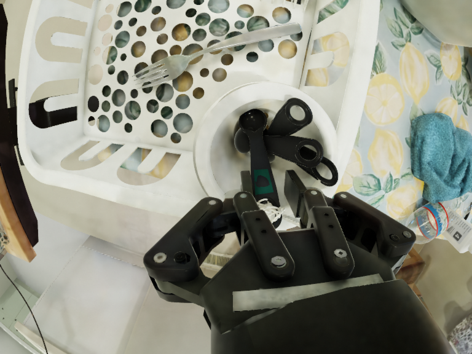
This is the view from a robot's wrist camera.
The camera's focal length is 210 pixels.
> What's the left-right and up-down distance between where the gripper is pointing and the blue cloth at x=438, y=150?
Go 11.0 inches right and 0.8 inches up.
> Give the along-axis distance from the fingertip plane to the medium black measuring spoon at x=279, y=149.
About 1.1 inches, forward only.
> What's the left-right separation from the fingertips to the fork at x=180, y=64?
Roughly 3.3 inches left for the fork at x=180, y=64.
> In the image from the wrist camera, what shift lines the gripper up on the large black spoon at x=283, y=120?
Move 0.6 inches right and 1.8 inches up to align with the large black spoon at x=283, y=120.
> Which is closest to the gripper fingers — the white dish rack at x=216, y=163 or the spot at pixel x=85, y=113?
Closer one's the white dish rack at x=216, y=163.
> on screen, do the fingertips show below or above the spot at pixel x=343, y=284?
In the image, the fingertips are above the spot at pixel x=343, y=284.
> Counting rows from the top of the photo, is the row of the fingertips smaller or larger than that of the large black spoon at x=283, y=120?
The row number is larger for the fingertips.
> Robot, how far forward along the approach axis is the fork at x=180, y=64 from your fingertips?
Estimated 4.0 inches.
